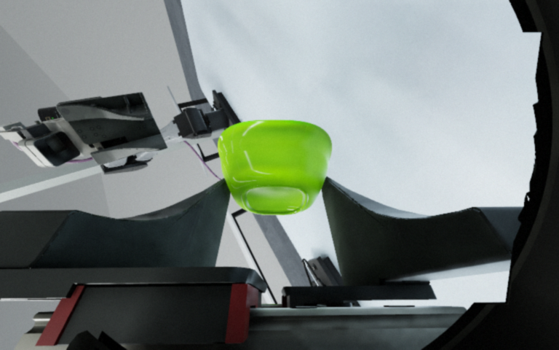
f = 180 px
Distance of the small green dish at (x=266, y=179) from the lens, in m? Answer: That's 0.119m.
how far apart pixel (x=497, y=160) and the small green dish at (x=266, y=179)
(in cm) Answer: Just about 17.1cm.
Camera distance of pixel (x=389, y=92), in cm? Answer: Approximately 17.8cm.
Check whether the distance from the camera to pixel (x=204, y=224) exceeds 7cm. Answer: Yep.
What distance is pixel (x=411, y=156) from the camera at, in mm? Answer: 183mm.
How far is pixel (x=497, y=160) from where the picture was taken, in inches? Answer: The camera is 5.2in from pixel (x=497, y=160).
